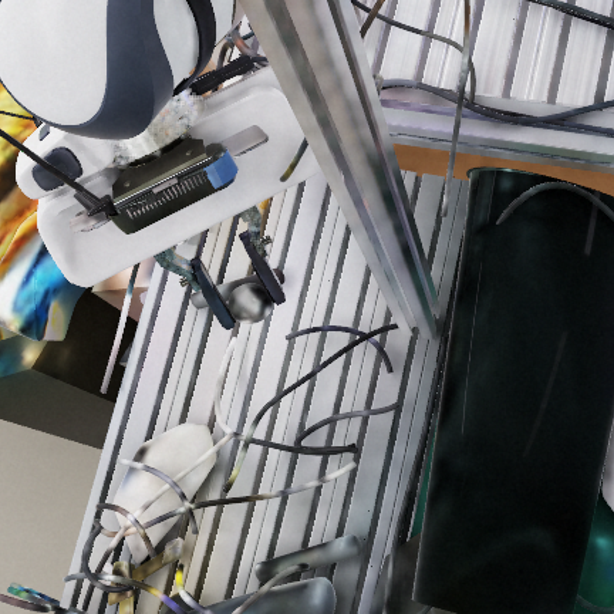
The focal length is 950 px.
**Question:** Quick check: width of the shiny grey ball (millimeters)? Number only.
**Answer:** 33

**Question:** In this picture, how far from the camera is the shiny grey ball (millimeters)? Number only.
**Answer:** 717

